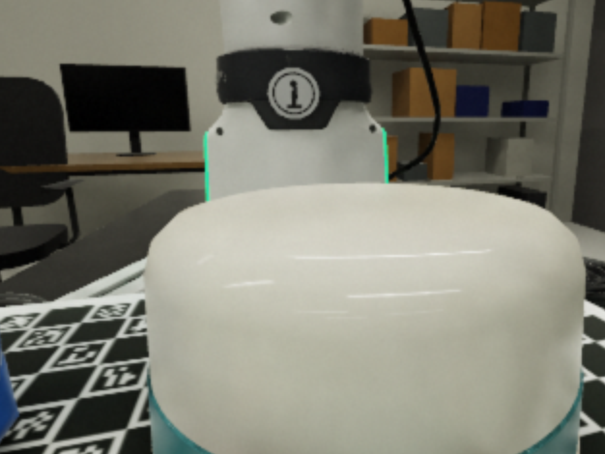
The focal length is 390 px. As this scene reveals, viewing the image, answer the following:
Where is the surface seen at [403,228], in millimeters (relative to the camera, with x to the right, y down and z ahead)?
(23, 0, 83)

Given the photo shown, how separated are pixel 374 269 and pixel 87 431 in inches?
4.61

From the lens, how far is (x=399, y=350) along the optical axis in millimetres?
63

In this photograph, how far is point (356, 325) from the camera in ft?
0.210

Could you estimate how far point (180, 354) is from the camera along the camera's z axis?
0.083 meters

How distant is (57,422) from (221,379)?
9.7 centimetres

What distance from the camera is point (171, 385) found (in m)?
0.088

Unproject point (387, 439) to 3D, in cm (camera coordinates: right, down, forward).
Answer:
(1.5, 3.5, 6.7)

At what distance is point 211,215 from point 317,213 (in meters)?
0.027

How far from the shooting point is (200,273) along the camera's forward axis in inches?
3.11

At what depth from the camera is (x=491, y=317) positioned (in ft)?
0.210

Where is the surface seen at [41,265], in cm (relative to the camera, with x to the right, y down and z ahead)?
(-27.7, 3.8, 48.7)

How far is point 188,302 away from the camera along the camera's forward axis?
79 millimetres

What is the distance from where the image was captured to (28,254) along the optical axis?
1577 millimetres

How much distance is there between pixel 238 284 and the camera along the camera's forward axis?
0.238ft
